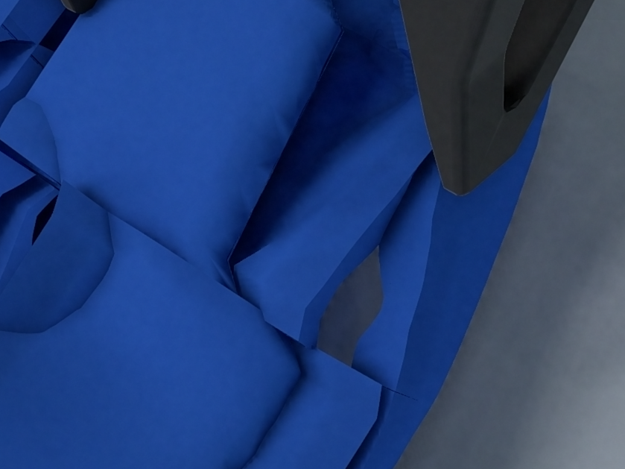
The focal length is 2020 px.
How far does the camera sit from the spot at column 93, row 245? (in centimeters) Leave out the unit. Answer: 31.0
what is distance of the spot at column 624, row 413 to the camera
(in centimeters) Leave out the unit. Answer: 37.1
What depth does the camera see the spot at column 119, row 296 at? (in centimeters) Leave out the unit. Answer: 31.1
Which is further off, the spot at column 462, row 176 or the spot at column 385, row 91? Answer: spot at column 385, row 91
